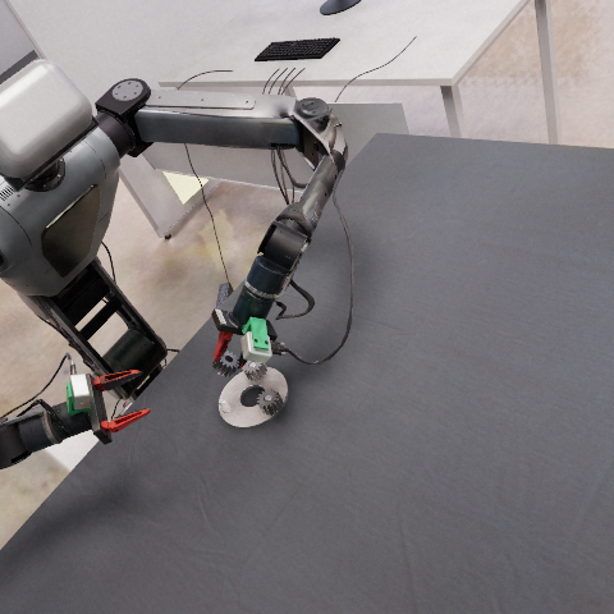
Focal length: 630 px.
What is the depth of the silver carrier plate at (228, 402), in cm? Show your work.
Actual size: about 13.1 cm
Opposite edges: (218, 406), (289, 392)
Apparent size = sqrt((289 - 218)^2 + (406 - 392)^2) = 72 px
Depth = focal length * actual size / apparent size = 630 * 13.1 / 72 = 114.6 cm
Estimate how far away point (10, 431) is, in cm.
100.1
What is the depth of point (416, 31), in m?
2.25
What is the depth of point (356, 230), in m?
1.40
